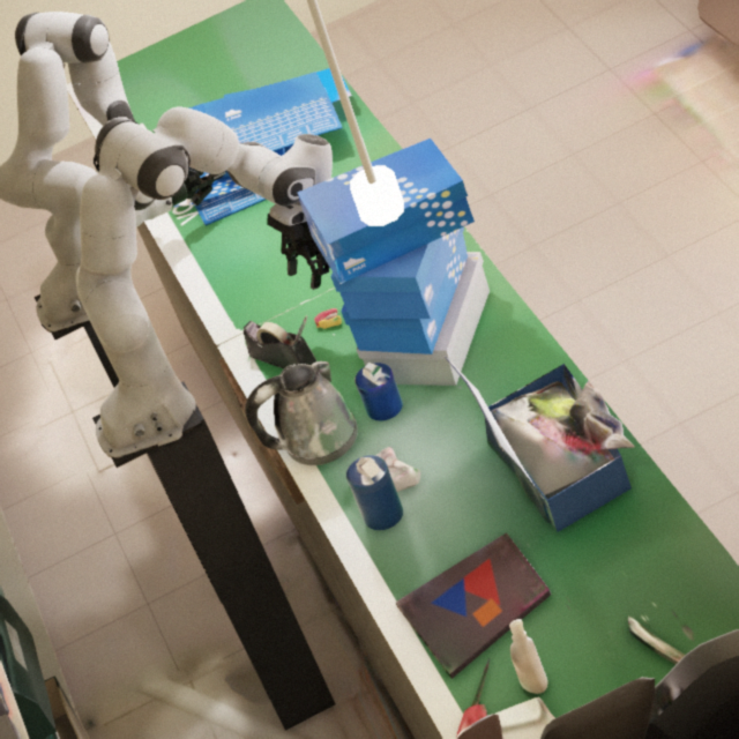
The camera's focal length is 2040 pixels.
Question: distance camera the steel kettle at (296, 393)
Answer: ~13.8 feet

Question: So how far away from us is the white shoebox at (456, 338) in this picture?
Answer: ~14.3 feet

Question: Find the real distance, not the image one, between the stacked blue shoebox at (410, 273) and the steel kettle at (296, 393).
Answer: ~1.1 feet

Question: Give me the direct distance from the tall blue canister at (374, 514) to the dark notebook at (448, 603).
Answer: ~0.9 feet

Question: What is the depth value of the stacked blue shoebox at (410, 273)?
Answer: ~13.5 feet

Question: Say the depth of the dark notebook at (448, 603).
Answer: ~12.9 feet

Question: dist the surface at (28, 724) to the white shoebox at (456, 338)?
Answer: ~4.2 feet

